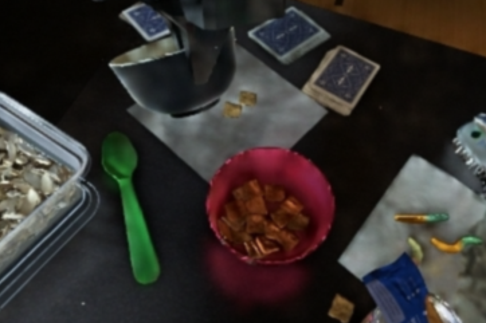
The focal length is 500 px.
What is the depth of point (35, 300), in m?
0.421
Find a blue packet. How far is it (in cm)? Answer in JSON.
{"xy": [403, 296], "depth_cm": 40.7}
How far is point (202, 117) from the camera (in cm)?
56.6
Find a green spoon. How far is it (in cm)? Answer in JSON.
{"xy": [120, 156], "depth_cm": 51.6}
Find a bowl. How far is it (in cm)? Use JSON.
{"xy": [155, 65], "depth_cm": 40.4}
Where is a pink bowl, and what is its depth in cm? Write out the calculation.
Position in the image: (300, 169)
Opposite edges: (226, 162), (314, 249)
Apparent span = √((314 − 226)² + (249 − 162)²) = 124 px
True span ≈ 12.0 cm
Depth = focal length × true span / apparent span = 500 × 12.0 / 124 = 48.4 cm
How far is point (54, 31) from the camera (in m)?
0.608
